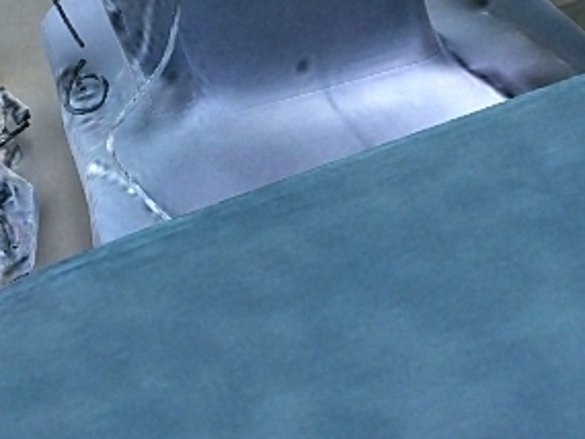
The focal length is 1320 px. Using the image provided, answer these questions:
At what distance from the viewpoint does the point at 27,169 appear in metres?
1.861

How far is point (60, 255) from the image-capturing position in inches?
66.73

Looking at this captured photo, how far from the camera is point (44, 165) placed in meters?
1.861

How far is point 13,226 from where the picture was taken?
1.685 meters
